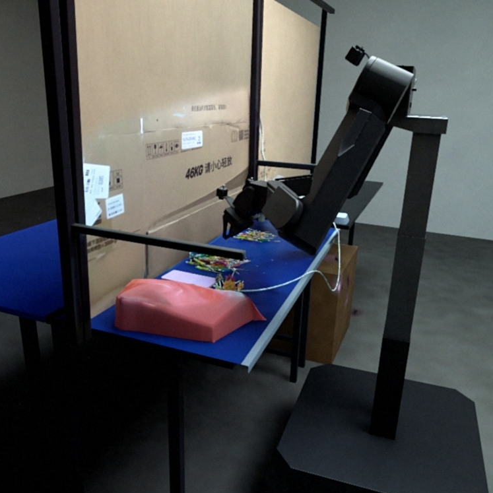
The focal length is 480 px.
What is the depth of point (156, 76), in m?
1.276
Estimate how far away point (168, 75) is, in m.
1.335
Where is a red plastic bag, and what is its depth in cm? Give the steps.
Location: (148, 305)
Endpoints: (115, 301), (251, 320)
Size in pixels = √((251 − 115)² + (320 − 301)²) = 137 px
Physical size ≈ 31.9 cm
Distance from the camera = focal length × physical size / size in pixels = 480 × 31.9 / 137 = 111.8 cm
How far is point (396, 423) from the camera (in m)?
1.511
